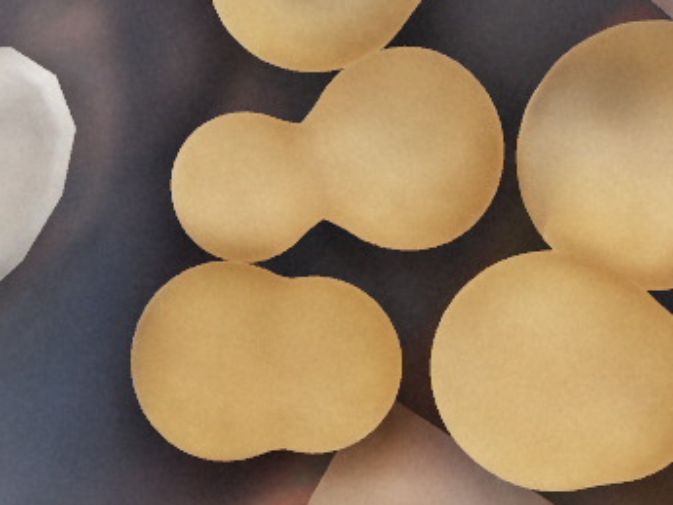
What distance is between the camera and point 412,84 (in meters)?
0.47

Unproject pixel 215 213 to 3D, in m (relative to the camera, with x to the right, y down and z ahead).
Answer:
(-0.014, -0.005, 0.473)

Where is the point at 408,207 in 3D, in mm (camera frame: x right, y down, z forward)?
(9, -5, 473)

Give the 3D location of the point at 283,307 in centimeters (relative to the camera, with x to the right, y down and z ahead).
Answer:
(-0.6, 0.6, 47.1)

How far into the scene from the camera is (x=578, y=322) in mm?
460

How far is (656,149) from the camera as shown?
0.46 meters

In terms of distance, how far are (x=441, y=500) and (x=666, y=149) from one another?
0.05 metres

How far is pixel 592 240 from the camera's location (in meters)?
0.47

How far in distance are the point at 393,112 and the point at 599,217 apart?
0.092ft

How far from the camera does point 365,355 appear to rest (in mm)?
470

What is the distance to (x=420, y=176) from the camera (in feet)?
1.55

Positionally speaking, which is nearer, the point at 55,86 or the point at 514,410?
the point at 514,410

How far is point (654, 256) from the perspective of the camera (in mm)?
465

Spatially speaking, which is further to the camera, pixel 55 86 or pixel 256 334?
pixel 55 86

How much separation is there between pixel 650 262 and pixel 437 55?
0.04 metres

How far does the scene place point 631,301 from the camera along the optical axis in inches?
18.28

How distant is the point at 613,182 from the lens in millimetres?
461

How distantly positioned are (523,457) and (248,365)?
0.03 metres

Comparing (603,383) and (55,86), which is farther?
(55,86)

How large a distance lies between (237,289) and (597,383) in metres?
0.04

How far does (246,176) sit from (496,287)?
3.3 cm
